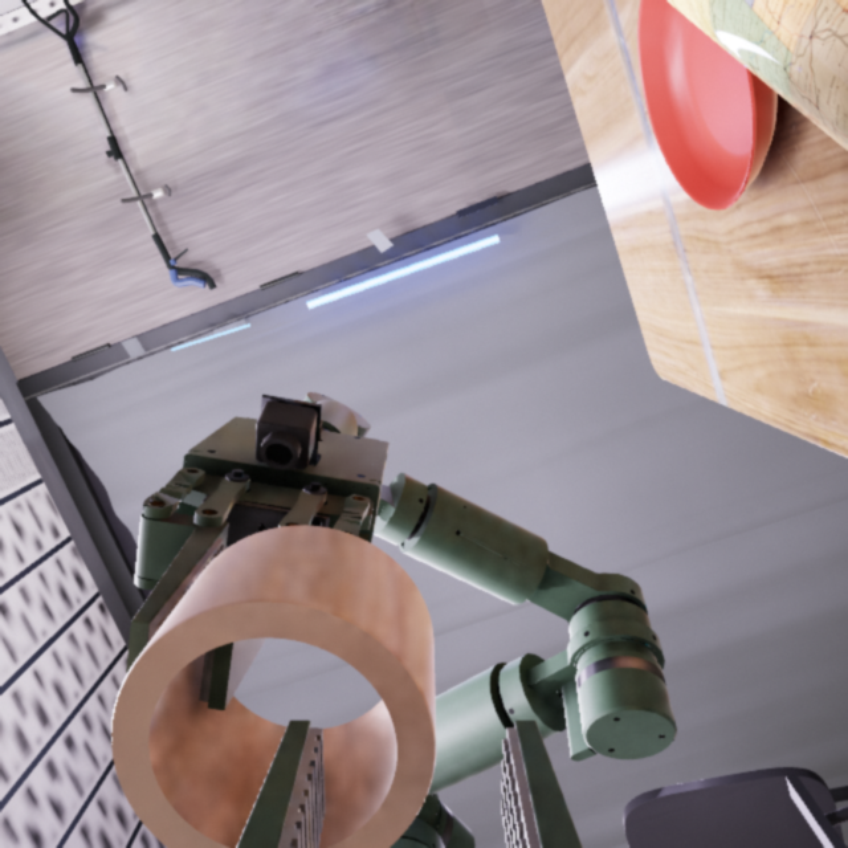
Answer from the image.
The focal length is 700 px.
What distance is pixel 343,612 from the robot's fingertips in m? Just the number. 0.04
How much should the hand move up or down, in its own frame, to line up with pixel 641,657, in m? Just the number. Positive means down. 0.18
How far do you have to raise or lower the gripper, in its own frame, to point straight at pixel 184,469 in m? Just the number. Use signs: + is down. -0.03
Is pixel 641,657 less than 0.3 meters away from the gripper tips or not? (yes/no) No
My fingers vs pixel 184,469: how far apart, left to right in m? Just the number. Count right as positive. -0.10
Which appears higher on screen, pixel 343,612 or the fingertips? Pixel 343,612
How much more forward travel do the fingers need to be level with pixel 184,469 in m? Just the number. 0.16
